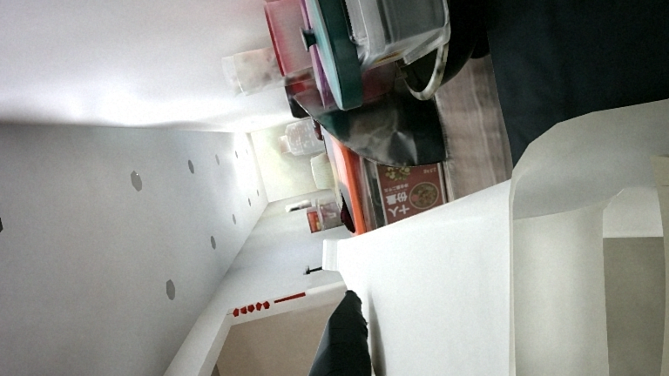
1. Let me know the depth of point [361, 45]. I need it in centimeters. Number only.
74.5
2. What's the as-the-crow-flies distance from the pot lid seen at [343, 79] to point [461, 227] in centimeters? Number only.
77.4
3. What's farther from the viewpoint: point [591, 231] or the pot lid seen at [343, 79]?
pot lid seen at [343, 79]
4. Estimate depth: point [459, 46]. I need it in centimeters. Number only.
78.2
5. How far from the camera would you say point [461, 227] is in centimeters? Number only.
3.2
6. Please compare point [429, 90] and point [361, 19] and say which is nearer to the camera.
point [361, 19]
